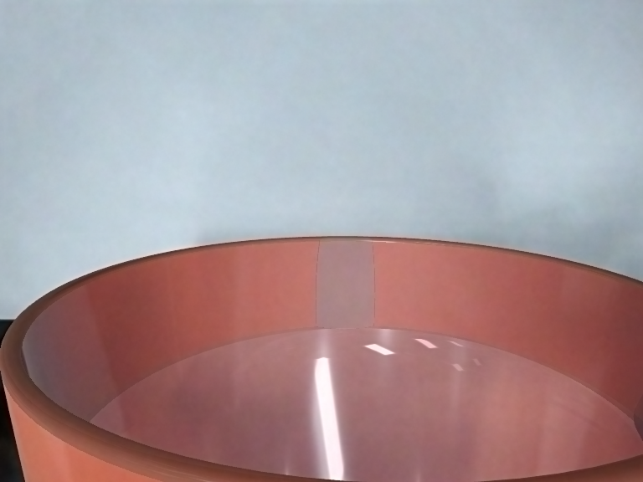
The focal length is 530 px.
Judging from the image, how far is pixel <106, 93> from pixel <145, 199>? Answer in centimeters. Around 2.1cm.
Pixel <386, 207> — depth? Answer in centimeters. Around 10.0cm.
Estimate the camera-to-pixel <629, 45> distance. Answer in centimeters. Around 9.7cm.
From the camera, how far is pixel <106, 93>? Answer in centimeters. Around 9.7cm.
